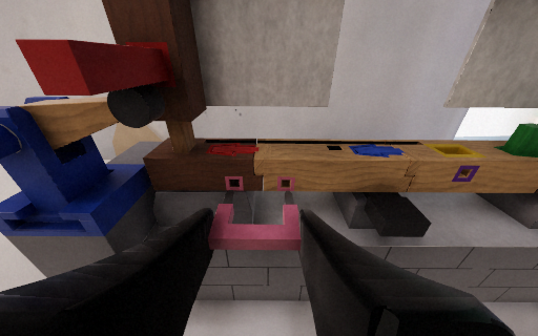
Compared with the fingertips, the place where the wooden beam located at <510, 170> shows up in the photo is higher.
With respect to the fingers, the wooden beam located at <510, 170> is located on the right.
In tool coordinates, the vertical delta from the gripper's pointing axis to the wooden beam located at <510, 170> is 0.020 m up.
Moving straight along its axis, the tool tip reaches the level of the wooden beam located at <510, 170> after 0.034 m.
